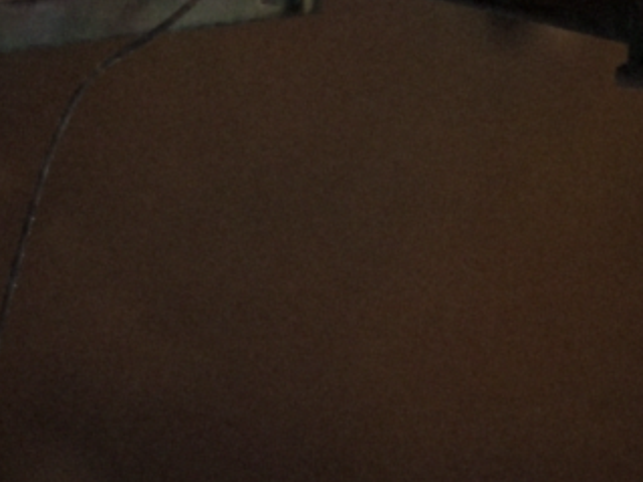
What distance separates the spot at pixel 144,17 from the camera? About 1129 mm
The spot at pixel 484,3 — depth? About 1042 mm
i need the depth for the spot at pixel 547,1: About 1014 mm
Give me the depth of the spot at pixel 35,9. About 1105 mm
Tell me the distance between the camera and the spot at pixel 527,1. About 1022 mm
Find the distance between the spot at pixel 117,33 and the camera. About 1126 mm
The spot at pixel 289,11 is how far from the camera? About 1161 mm
